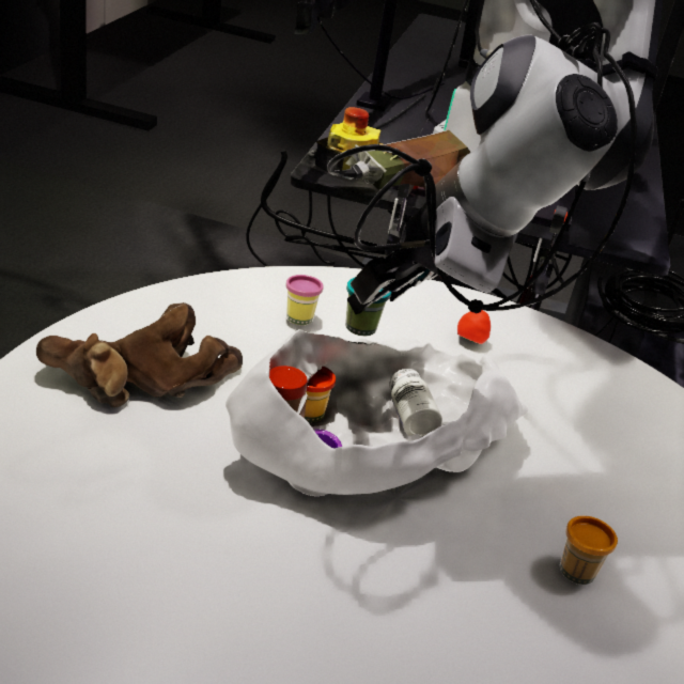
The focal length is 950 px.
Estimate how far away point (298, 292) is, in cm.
125.1
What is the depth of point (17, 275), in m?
2.60
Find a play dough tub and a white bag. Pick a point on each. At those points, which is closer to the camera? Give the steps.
Play dough tub: at (300, 311), depth ≈ 127.2 cm
White bag: at (378, 455), depth ≈ 94.9 cm
Depths: 94.9 < 127.2
Closer: white bag
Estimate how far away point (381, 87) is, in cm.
179.0
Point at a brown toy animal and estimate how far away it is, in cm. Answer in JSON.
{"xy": [165, 360], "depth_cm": 110.2}
